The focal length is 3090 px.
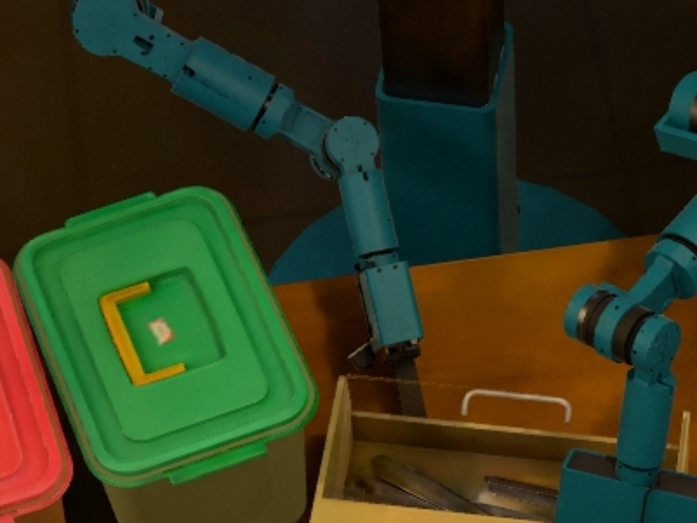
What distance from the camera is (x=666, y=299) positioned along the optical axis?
300.0 centimetres

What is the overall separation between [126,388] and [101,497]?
0.741 ft

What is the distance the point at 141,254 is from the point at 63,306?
0.329 feet

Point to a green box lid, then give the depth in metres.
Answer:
[185,322], 3.197 metres

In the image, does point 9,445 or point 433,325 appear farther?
point 433,325

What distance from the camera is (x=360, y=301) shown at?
11.351 ft

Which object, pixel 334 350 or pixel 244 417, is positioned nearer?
pixel 244 417

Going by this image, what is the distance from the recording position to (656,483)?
2983mm

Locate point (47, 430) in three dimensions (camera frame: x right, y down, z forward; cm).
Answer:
(-30.3, 17.0, 311.0)

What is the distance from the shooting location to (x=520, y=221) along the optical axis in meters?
4.17

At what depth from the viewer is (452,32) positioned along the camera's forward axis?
347.6 centimetres

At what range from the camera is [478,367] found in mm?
3396

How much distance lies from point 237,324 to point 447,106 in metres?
0.52

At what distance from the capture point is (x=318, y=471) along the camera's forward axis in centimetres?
332.6

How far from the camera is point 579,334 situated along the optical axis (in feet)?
9.74

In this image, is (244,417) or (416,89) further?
(416,89)

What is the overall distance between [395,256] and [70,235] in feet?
1.15

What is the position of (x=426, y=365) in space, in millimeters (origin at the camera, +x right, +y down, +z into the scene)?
(86, 115, 3402)
